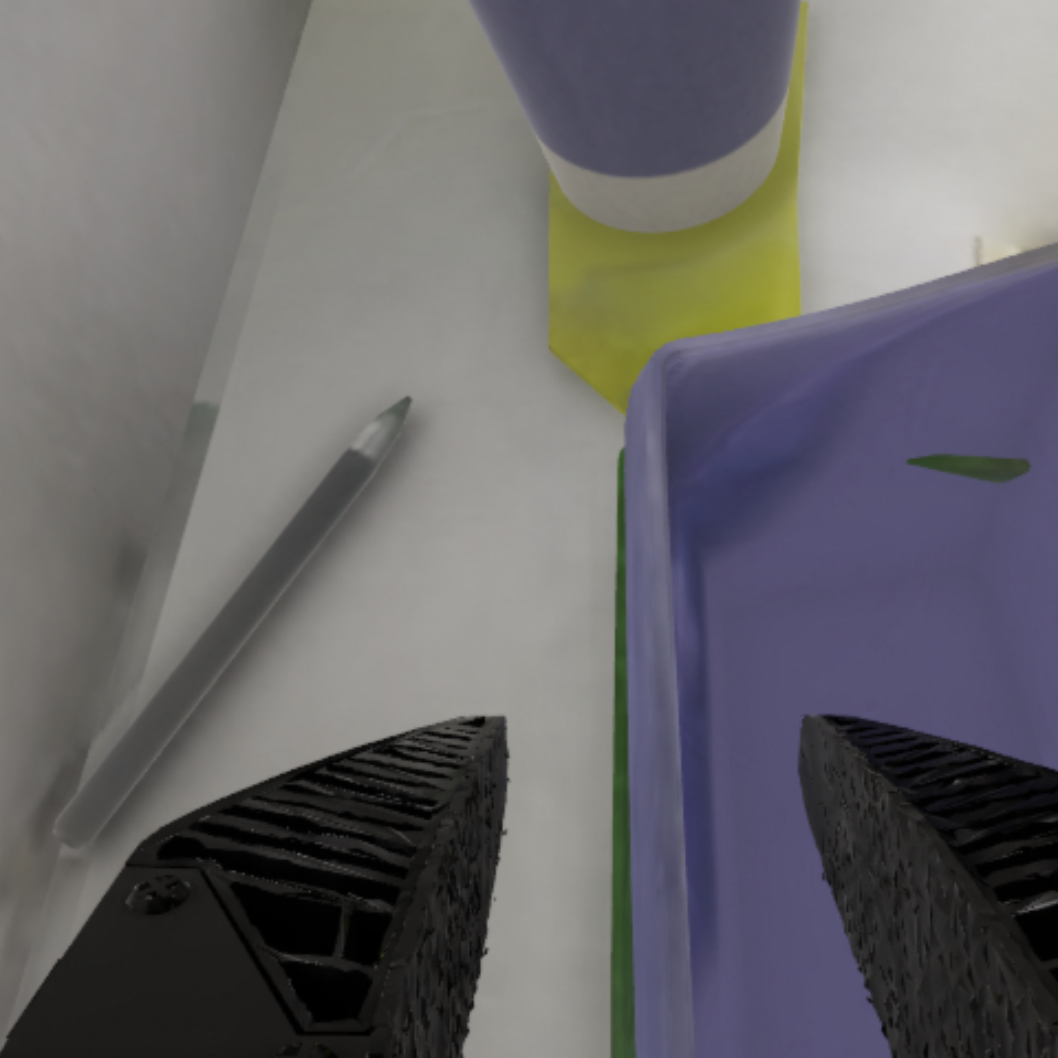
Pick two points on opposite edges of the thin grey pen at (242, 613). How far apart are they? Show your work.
True size: about 12.8 cm
Edges: (64, 843), (409, 399)
Apparent size = sqrt((409 - 64)^2 + (843 - 399)^2) = 562 px
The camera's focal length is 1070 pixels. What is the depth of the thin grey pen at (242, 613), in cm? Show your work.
Depth = focal length * true size / apparent size = 1070 * 12.8 / 562 = 24.4 cm
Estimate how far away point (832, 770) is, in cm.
12.4
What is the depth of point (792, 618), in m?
0.230
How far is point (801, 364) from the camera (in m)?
0.179
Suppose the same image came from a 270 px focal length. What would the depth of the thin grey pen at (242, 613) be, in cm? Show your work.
Depth = focal length * true size / apparent size = 270 * 12.8 / 562 = 6.1 cm
